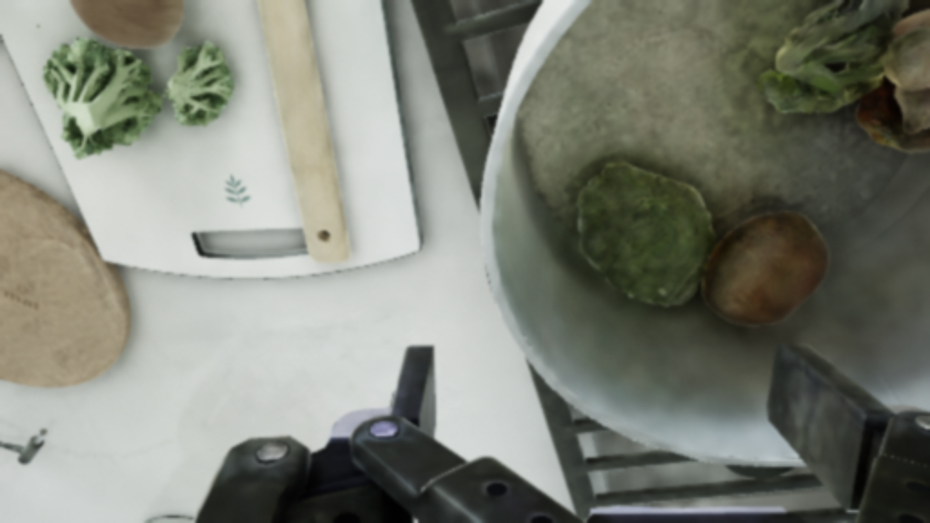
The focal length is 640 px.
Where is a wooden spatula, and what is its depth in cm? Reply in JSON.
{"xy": [280, 42], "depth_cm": 32.2}
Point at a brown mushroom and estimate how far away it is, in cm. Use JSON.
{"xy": [771, 284], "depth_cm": 26.8}
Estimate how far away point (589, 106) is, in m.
0.269
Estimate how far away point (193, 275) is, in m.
0.414
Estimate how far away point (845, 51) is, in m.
0.223
